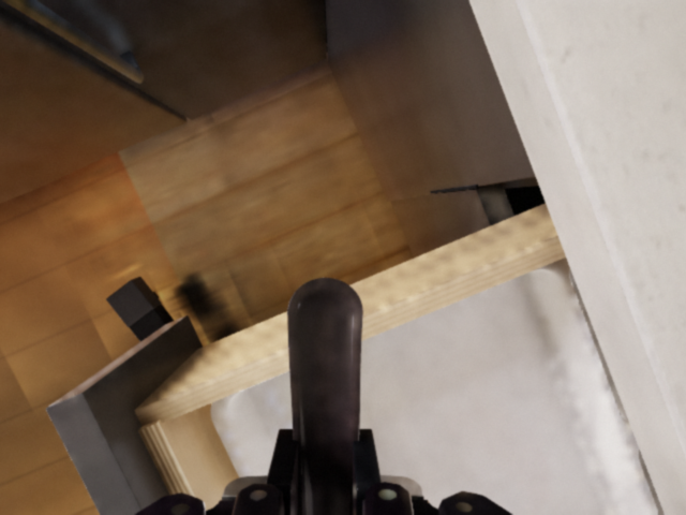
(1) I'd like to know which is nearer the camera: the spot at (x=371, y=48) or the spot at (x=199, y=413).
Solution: spot at (x=199, y=413)
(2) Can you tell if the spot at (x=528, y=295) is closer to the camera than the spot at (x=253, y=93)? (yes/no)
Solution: yes
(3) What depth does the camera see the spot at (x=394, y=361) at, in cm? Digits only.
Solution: 32.8
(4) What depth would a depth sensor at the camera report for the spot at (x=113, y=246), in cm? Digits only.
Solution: 106.9
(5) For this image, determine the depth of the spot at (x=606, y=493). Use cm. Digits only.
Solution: 33.9
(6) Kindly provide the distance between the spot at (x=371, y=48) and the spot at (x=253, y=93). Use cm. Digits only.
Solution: 60.9
